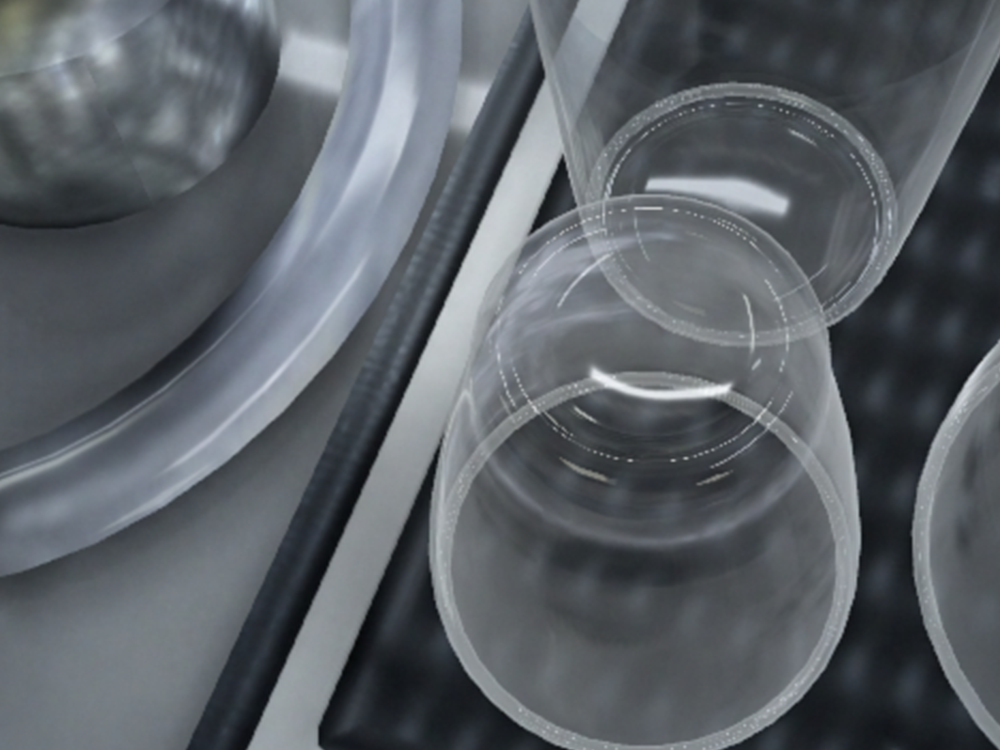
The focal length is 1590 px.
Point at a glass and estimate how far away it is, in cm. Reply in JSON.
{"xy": [672, 366], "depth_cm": 15.0}
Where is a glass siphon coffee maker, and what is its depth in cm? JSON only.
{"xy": [58, 473], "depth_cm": 20.7}
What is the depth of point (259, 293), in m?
0.219
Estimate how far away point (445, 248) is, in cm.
22.1
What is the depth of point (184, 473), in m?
0.209
